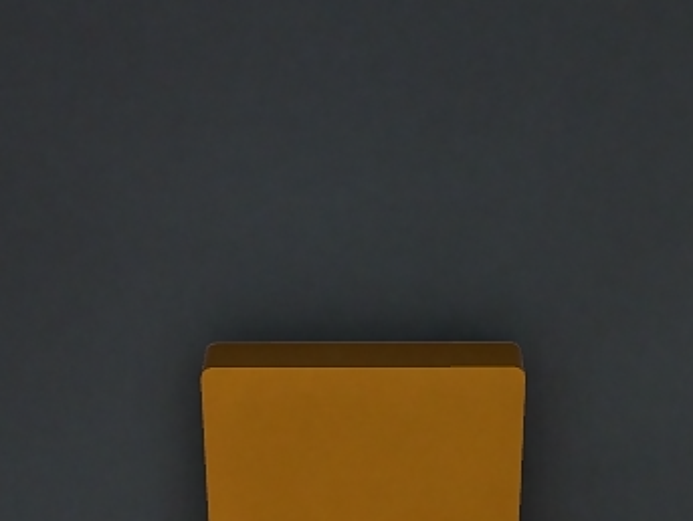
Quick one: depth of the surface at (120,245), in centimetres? About 13.4 cm
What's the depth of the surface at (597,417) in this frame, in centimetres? About 14.0 cm
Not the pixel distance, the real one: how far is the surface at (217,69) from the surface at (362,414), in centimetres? About 2.9 cm
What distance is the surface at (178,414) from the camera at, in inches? About 5.5 in
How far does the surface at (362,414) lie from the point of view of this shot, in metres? About 0.135 m
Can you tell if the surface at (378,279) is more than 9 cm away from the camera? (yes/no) Yes
